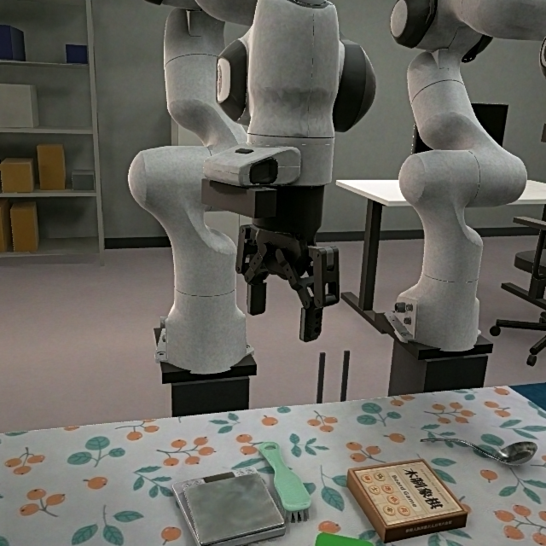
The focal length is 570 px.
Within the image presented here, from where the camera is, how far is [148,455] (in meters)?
0.789

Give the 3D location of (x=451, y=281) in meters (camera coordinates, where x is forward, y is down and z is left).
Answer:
(1.107, 0.018, -0.349)

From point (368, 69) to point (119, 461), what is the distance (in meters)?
0.596

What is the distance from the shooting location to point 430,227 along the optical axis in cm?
109.6

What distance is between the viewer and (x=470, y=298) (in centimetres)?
112.3

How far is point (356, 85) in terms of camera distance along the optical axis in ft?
2.045

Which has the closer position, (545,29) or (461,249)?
(545,29)

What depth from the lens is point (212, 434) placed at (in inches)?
33.19

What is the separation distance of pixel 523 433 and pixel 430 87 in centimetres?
67.0

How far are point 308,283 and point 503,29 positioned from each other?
0.667 m

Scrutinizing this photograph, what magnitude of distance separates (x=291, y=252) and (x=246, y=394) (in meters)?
0.514

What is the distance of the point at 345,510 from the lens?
0.698 m

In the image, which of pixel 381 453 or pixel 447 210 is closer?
pixel 381 453

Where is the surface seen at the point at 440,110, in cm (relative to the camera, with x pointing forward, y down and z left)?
(110.1, -31.6, -32.6)

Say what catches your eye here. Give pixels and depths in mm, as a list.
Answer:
- silver metal spoon (513, 452): 809 mm
- light green brush (293, 491): 693 mm
- digital scale (215, 512): 661 mm

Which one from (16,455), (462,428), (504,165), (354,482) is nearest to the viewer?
(354,482)

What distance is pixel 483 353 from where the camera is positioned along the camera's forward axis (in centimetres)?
116.3

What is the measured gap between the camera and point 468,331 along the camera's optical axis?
1138 millimetres
